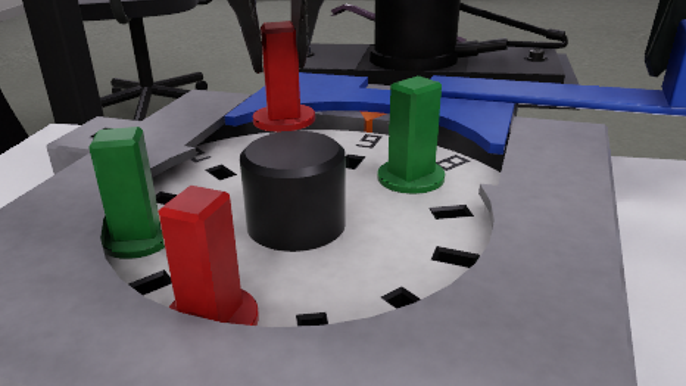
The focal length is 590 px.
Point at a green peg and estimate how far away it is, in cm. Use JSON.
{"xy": [128, 199], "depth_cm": 18.6}
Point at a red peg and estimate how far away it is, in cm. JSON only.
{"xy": [283, 77], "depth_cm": 22.4}
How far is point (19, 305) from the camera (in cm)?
15.6
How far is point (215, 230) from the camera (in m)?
0.141
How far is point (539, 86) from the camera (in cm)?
26.9
